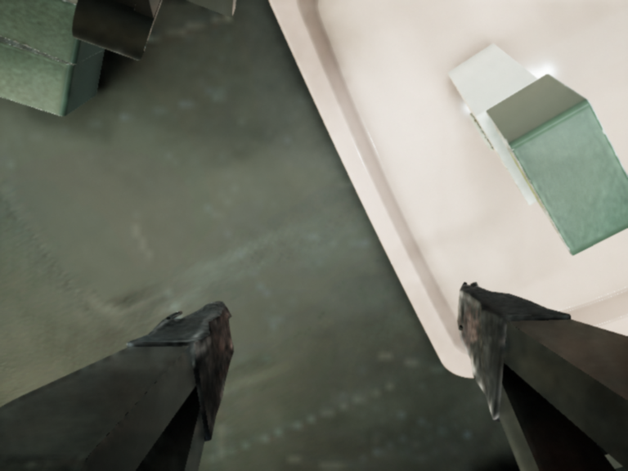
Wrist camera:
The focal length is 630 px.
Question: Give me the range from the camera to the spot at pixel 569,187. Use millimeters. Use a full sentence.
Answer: The spot at pixel 569,187 sits 160 millimetres from the camera.

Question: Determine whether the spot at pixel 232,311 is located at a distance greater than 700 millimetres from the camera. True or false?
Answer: false

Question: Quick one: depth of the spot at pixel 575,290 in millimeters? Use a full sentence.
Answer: From the viewpoint of this photo, the spot at pixel 575,290 is 296 millimetres away.

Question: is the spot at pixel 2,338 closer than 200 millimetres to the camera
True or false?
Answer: false

